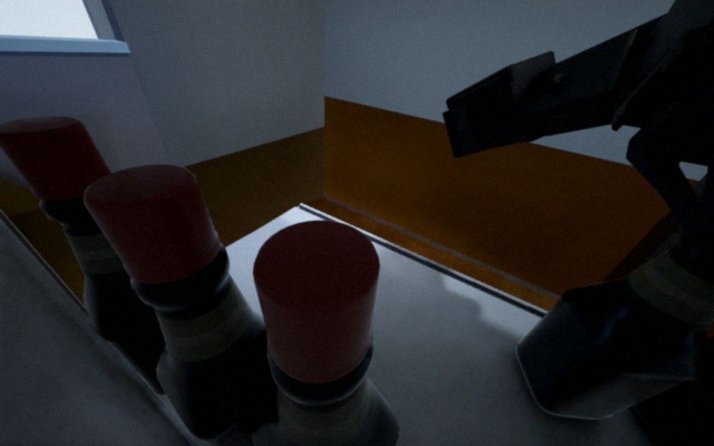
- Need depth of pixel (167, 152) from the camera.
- 115.3cm.
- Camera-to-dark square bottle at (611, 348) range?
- 16.0cm.
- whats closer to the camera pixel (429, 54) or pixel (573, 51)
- Pixel (573, 51).
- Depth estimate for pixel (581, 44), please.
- 104.4cm.
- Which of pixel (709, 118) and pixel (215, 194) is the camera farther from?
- Pixel (215, 194).
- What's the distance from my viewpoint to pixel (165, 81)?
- 104.9cm.
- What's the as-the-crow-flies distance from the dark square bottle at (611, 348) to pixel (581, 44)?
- 141.3cm.
